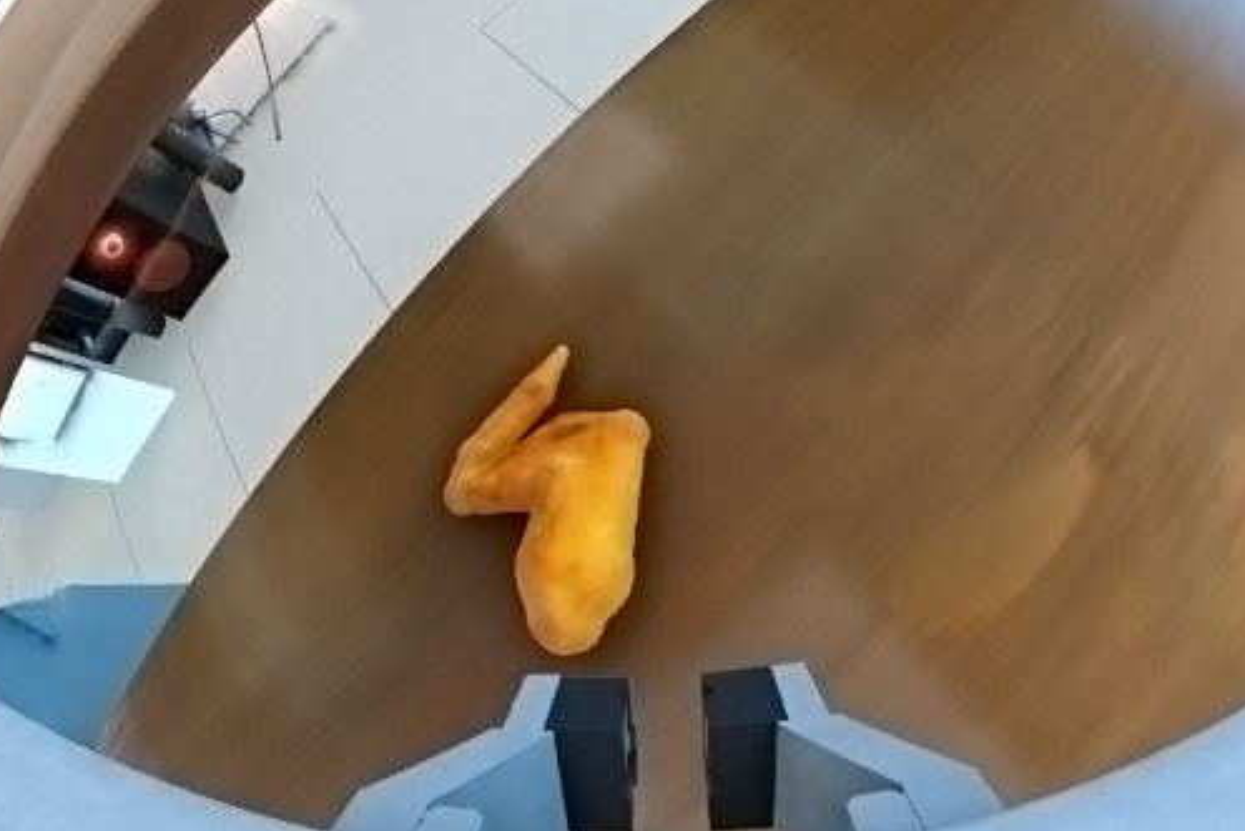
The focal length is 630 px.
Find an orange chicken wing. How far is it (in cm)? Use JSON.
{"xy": [578, 573], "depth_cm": 12.6}
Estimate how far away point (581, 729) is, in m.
0.064
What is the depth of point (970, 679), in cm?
12.3
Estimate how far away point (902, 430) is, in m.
0.141
